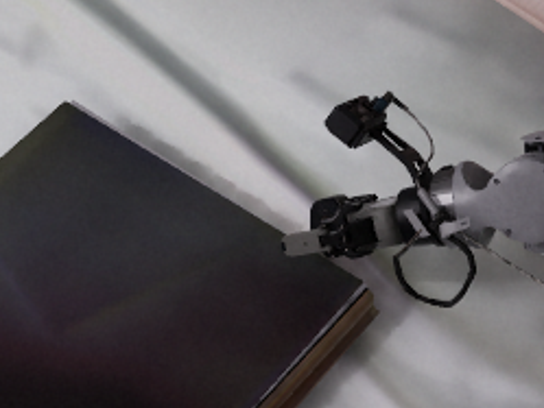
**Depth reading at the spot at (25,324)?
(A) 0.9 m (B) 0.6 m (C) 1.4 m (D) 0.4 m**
(C)

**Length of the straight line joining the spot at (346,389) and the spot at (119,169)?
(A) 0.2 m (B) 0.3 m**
(B)

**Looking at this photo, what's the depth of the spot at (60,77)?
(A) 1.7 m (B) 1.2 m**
(A)

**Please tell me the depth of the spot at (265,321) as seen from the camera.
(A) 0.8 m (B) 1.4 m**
(B)

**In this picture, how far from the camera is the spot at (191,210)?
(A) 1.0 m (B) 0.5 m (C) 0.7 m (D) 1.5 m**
(D)

